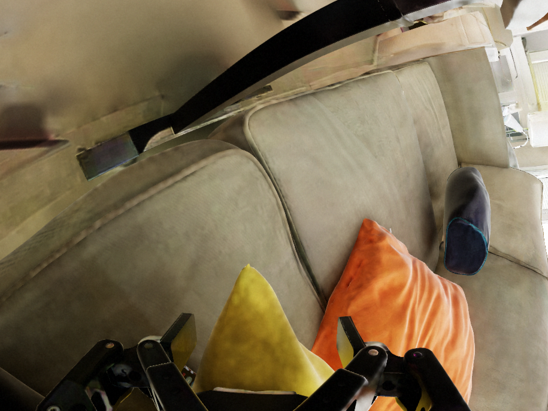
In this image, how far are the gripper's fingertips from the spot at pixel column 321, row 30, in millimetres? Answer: 321 mm
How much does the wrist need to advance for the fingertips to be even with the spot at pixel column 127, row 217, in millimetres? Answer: 64 mm
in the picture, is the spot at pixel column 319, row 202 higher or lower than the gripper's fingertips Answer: higher
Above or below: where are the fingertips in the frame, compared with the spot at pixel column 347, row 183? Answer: below
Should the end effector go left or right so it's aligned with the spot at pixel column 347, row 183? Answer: right
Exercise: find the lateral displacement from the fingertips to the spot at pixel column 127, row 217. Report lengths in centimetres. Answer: left by 12.9 cm
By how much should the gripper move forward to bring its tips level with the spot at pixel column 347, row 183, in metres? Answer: 0.260 m
